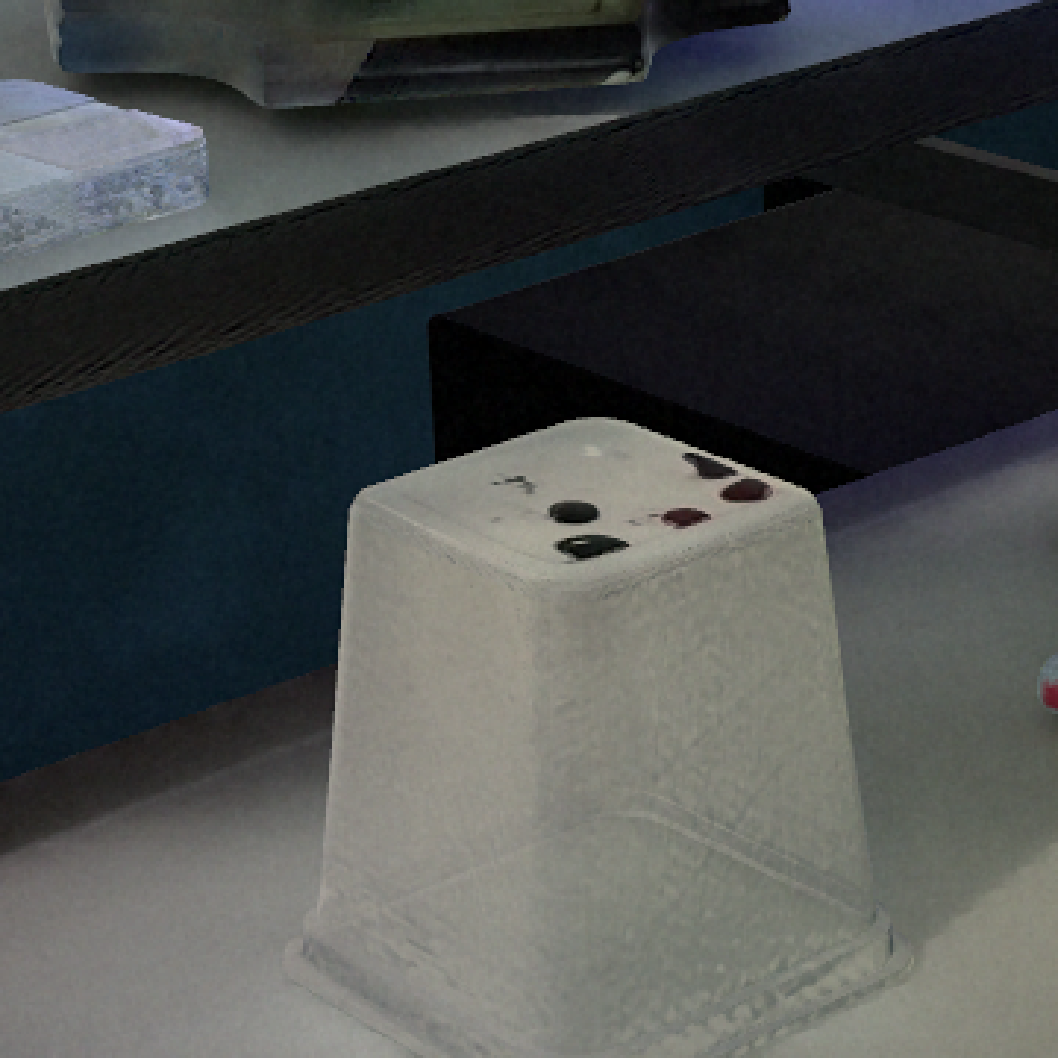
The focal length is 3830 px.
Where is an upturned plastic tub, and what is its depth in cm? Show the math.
Position in the image: (624, 803)
Opposite edges: (332, 737), (852, 737)
Size in pixels = 852 - 332 = 520 px
True size ≈ 7.6 cm
Distance from the camera = focal length * true size / size in pixels = 3830 * 7.6 / 520 = 56.0 cm
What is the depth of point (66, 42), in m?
0.66
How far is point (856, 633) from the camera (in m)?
0.69
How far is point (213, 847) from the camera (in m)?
0.61
